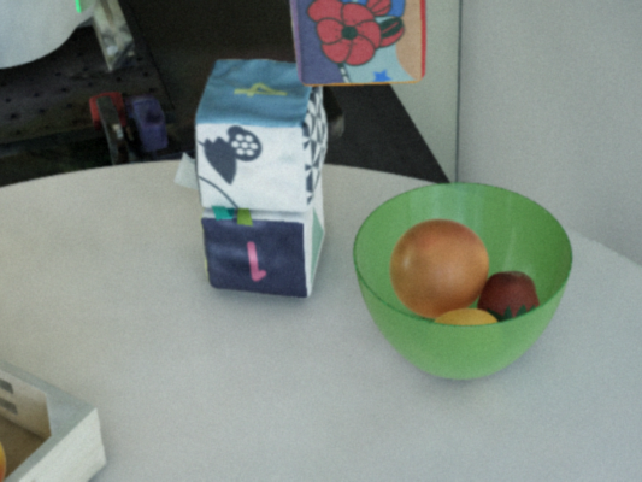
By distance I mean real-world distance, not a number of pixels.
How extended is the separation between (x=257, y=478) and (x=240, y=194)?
207 millimetres

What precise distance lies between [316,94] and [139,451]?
0.278 metres

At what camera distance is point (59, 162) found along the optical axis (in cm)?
160.3

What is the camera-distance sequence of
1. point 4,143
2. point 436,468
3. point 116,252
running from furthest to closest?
point 4,143 → point 116,252 → point 436,468

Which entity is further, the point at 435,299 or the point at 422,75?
the point at 435,299

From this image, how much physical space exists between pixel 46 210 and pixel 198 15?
1.292 feet

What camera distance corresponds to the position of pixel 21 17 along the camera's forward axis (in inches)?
64.49

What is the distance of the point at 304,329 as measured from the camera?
4.392 feet

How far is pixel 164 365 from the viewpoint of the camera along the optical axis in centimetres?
131.4

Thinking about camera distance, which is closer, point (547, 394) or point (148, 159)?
point (547, 394)

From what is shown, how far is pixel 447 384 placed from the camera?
1293mm

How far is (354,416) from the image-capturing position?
1272 mm

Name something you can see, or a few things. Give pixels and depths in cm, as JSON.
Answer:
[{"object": "fabric cube", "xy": [271, 117], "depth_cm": 126.7}, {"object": "orange fruit", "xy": [430, 278], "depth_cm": 128.1}]

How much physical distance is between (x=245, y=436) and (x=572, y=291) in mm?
279

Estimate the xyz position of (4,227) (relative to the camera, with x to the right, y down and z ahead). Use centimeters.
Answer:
(-24.8, -1.1, 143.4)

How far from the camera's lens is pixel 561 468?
48.47 inches

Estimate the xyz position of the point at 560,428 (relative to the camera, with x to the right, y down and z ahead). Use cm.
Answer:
(16.5, 12.9, 125.9)

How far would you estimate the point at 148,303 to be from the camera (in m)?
1.364
